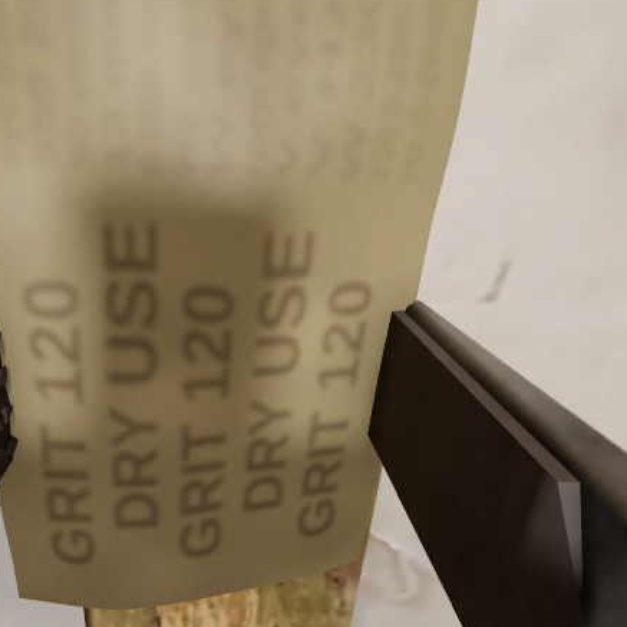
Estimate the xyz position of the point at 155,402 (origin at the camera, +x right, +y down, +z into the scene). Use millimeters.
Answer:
(-25, 15, 75)

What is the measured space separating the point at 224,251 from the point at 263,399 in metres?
0.03

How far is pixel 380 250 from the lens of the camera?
0.08m

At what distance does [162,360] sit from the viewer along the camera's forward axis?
0.243ft

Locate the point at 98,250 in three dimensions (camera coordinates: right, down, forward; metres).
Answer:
(-0.031, -0.008, 0.069)

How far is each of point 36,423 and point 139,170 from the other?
0.04 m

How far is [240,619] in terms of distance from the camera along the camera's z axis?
0.368ft

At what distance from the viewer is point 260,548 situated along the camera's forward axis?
0.301 feet

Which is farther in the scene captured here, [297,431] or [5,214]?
[297,431]

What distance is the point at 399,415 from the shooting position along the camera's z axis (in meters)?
0.08

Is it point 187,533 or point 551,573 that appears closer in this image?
point 551,573

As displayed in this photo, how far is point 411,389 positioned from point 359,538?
4.5 centimetres

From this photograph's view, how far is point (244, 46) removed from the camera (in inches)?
2.66

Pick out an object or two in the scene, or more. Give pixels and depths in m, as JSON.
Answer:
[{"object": "brown sandpaper", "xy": [297, 137], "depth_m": 0.072}]

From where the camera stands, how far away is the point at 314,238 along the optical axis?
0.250ft

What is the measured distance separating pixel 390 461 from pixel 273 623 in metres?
0.07

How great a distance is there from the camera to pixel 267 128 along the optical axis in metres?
0.07
